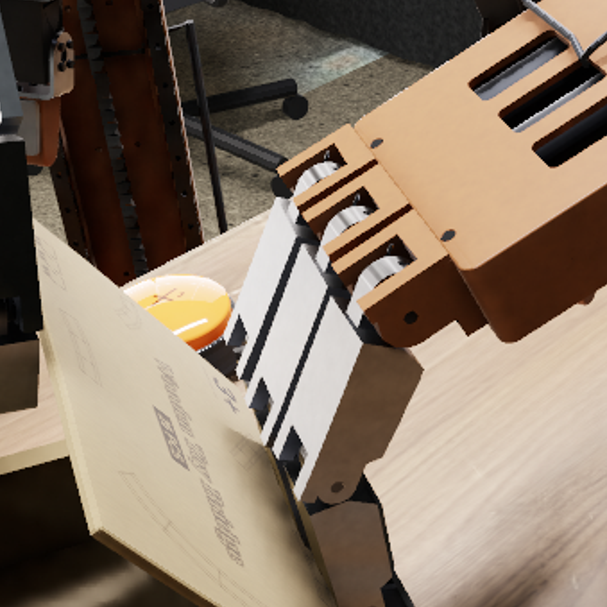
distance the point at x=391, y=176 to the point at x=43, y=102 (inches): 7.2
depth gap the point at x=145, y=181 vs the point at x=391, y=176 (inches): 35.9
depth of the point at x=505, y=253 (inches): 15.8
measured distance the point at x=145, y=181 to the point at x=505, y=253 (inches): 39.4
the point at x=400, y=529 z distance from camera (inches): 24.0
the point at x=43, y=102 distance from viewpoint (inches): 22.3
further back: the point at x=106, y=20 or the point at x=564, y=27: point at x=106, y=20
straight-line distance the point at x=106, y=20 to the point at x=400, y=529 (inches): 31.4
